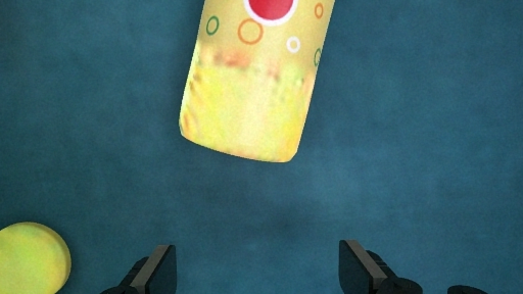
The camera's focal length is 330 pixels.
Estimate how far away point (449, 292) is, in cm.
10.1
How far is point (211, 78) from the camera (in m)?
0.136
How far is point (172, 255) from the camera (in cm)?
14.1
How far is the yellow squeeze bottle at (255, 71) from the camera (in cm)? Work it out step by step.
Physical size ≈ 5.5 cm
Edge pixels: (192, 57), (314, 84)
Size in pixels = √((314 − 192)² + (84 − 57)²) = 125 px
Distance from the camera = focal length × physical size ÷ size in pixels = 330 × 5.5 ÷ 125 = 14.5 cm
